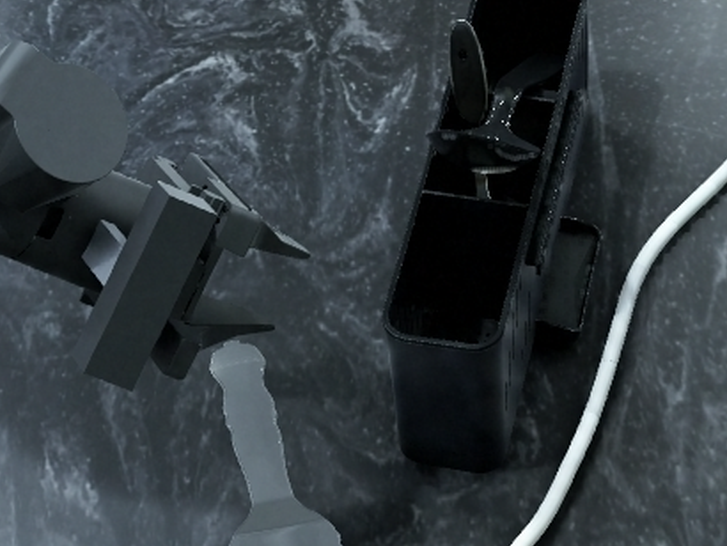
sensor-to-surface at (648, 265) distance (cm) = 192
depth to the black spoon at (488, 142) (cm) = 176
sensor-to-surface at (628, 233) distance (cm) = 194
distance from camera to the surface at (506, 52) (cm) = 197
